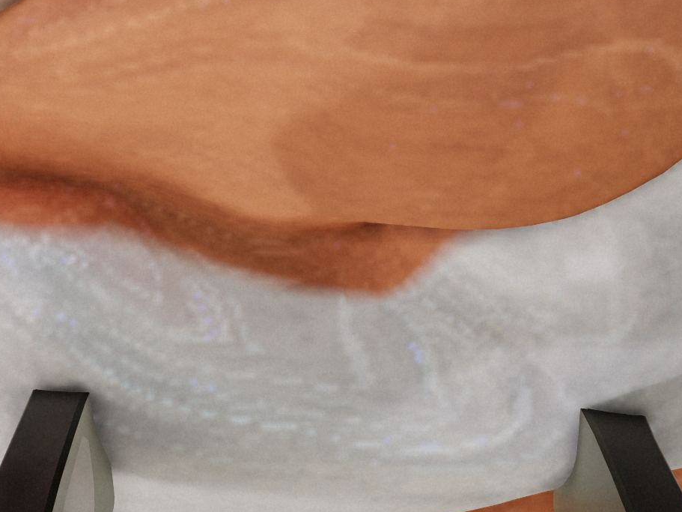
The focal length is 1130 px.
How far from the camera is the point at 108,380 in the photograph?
0.432 ft

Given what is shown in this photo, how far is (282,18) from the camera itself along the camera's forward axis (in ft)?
0.364

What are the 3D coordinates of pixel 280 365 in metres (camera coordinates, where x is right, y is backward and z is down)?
(-0.007, -0.135, 0.013)

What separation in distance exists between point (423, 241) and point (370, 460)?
2.9 centimetres

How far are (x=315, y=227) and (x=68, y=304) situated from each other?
30 millimetres

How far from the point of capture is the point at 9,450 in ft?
0.395

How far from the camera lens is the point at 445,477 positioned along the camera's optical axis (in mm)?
140

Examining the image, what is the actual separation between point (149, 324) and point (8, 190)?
0.023 metres

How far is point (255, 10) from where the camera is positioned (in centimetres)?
11.2

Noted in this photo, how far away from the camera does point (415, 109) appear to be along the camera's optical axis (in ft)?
0.362

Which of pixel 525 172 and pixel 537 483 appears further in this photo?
pixel 537 483

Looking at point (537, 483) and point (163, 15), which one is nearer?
point (163, 15)

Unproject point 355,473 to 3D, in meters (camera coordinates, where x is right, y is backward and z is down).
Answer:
(0.002, -0.141, 0.027)

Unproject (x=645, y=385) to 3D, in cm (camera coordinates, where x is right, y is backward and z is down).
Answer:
(3.4, -12.8, 1.5)

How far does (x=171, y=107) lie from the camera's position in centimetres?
11.8

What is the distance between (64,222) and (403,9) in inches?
1.83

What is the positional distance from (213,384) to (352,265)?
22mm

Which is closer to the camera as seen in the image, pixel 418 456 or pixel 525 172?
pixel 525 172

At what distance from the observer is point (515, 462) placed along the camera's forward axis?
13.7cm

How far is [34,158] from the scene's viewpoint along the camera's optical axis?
0.426 ft

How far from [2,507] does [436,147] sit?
0.184 feet
